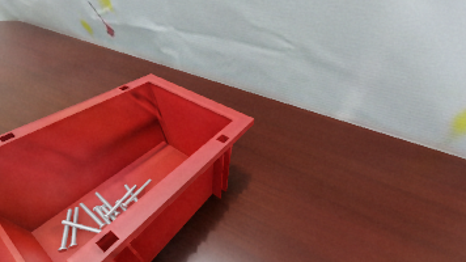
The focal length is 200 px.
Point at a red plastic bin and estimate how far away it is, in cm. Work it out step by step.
Pixel: (7, 206)
Edges: (10, 131), (155, 256)
Apparent size = sqrt((155 - 10)^2 + (256 - 131)^2) = 191 px
Physical size: about 11.4 cm
Depth = focal length * physical size / apparent size = 200 * 11.4 / 191 = 11.9 cm
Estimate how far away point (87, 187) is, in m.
0.16
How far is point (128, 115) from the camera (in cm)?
16.7
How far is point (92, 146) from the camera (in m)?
0.15
